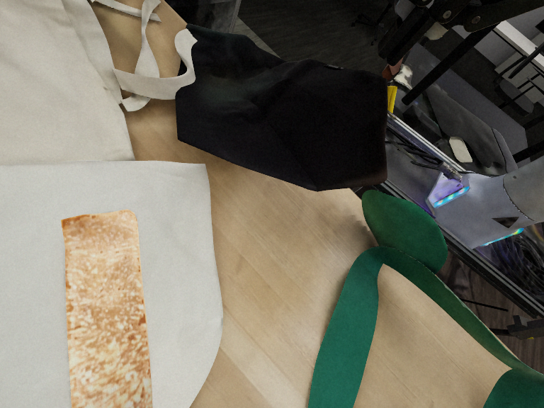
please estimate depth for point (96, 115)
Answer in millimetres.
257
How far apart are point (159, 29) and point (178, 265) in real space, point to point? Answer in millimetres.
390
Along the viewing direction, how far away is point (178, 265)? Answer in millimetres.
215
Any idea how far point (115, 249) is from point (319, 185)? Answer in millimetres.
164
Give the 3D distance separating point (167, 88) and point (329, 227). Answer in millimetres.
278
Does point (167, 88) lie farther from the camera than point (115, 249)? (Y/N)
Y.
